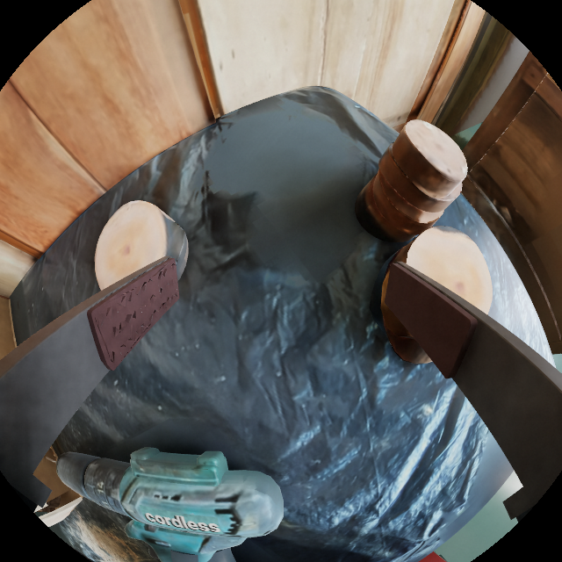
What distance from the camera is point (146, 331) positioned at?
0.07 meters

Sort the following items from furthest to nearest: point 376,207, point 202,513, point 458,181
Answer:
point 376,207
point 458,181
point 202,513

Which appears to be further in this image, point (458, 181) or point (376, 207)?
point (376, 207)

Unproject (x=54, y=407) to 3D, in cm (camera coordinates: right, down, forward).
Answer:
(-5.0, 2.8, 2.8)

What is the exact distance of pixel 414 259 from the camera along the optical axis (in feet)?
0.42

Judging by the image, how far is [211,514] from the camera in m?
0.08

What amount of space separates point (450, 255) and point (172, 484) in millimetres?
232

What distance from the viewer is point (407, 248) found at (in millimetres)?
134

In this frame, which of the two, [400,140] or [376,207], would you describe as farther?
[376,207]

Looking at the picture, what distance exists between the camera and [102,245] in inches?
6.10

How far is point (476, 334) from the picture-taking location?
44 mm

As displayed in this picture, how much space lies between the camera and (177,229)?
0.16m

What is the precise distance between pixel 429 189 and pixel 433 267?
4.9 cm

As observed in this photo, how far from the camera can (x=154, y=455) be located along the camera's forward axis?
0.361 feet

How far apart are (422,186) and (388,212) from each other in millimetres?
34

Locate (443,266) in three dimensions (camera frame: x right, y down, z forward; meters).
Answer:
(0.107, -0.010, 0.128)

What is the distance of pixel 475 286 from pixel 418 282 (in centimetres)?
10.2
